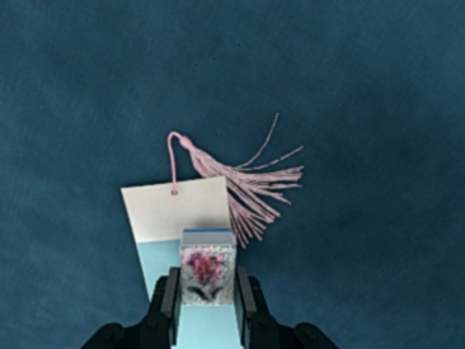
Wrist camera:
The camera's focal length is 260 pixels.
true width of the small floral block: 32 millimeters
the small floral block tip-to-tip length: 48 millimeters
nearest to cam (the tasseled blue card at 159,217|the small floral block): the small floral block
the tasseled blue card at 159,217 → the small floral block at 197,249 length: 44 millimeters
